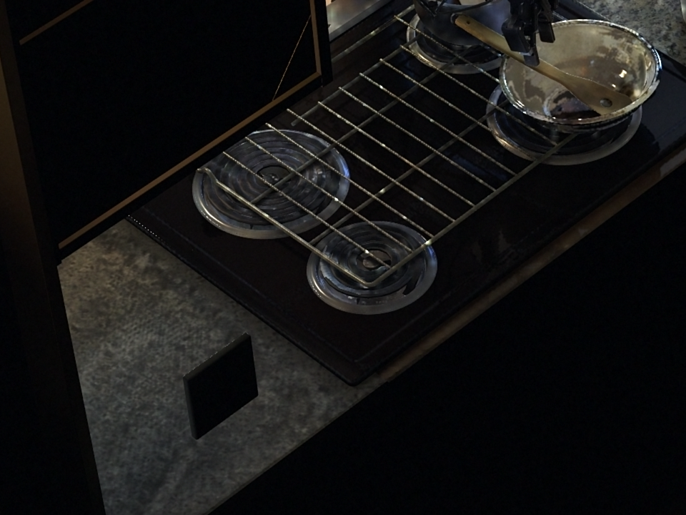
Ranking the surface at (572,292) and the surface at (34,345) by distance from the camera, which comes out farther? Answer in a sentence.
The surface at (572,292) is deeper.
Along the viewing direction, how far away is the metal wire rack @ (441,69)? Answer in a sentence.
Its depth is about 14.6 ft.
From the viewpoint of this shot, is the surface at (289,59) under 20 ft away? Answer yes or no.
Yes
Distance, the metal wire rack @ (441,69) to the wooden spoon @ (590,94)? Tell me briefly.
About 0.8 ft.
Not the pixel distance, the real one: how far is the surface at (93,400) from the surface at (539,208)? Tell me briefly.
Around 2.3 ft, point to point.
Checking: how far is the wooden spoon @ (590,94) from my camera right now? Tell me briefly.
14.2 ft or so.
